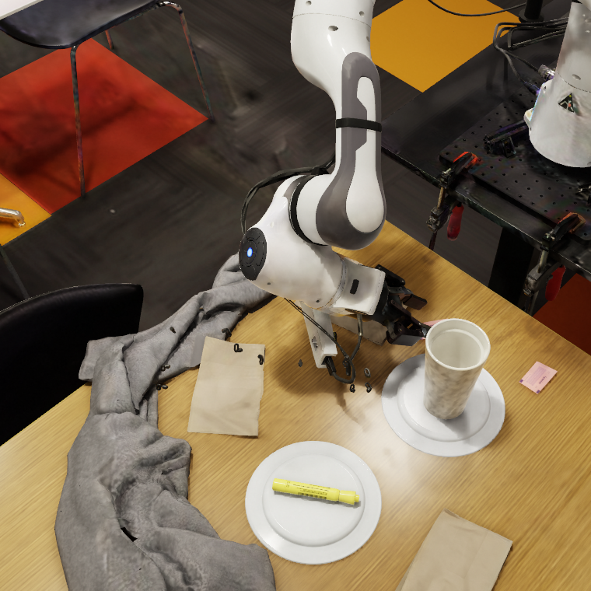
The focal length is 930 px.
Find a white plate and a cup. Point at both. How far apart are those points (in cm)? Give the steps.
White plate: pixel (305, 531), depth ~ 125.5 cm
Cup: pixel (449, 350), depth ~ 135.7 cm
Gap in the image plane ~ 31.3 cm
Depth gap = 135.7 - 125.5 = 10.2 cm
Straight-line distance = sqrt(gap in the image plane**2 + depth gap**2) = sqrt(31.3**2 + 10.2**2) = 32.9 cm
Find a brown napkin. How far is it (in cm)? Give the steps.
Position in the image: (472, 556)
Edge pixels: (418, 550), (492, 587)
Span in pixels = sqrt((492 - 418)**2 + (587 - 550)**2) = 83 px
Actual span ~ 10.8 cm
Depth = focal length * actual span / span in pixels = 930 * 10.8 / 83 = 121.0 cm
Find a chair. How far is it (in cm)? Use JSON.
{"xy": [62, 33], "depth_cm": 245.3}
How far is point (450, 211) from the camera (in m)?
1.62
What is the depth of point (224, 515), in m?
1.27
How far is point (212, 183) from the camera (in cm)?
279.9
